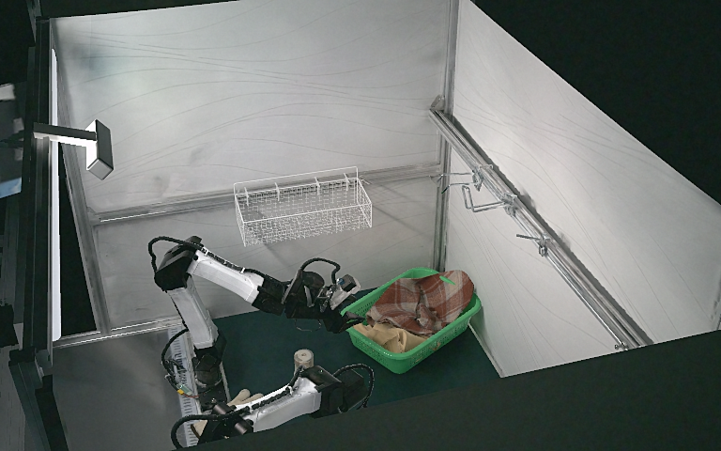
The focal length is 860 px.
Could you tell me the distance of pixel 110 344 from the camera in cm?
246.2

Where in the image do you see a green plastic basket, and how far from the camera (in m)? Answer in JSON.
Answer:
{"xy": [459, 327], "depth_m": 2.461}

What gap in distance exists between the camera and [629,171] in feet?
5.20

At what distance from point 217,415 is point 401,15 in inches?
47.35

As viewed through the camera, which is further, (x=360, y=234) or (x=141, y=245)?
(x=360, y=234)

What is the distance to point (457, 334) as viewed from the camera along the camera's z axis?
8.146 feet

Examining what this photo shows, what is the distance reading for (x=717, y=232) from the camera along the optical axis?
1380 mm

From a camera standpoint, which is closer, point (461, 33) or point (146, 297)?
point (461, 33)

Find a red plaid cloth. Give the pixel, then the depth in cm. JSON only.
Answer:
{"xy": [421, 304], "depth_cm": 249.3}

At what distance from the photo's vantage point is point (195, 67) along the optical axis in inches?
85.99

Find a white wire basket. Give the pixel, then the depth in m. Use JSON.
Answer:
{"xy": [237, 203], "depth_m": 2.345}

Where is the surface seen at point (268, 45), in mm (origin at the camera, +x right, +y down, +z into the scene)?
(-235, -462, 2215)

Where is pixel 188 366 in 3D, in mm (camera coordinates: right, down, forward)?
(-476, 391, 2384)

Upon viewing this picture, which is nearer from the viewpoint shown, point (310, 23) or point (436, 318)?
point (310, 23)

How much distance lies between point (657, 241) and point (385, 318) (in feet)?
3.33

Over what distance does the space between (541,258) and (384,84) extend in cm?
68.1

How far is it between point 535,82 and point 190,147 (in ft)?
3.07

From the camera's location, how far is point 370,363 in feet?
7.87

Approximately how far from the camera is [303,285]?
2085 millimetres

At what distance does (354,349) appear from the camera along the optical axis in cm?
245.0
